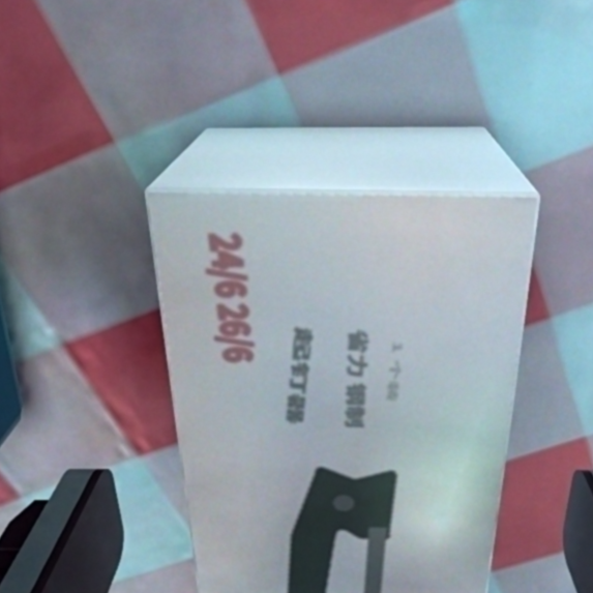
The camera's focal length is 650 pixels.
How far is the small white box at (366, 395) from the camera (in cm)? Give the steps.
True size ≈ 6.2 cm
Edges: (172, 395), (515, 395)
Apparent size = 515 - 172 = 343 px
Distance = focal length × true size / apparent size = 650 × 6.2 / 343 = 11.7 cm
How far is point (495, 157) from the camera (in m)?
0.120
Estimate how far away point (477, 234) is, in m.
0.104
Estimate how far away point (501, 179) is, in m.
0.108
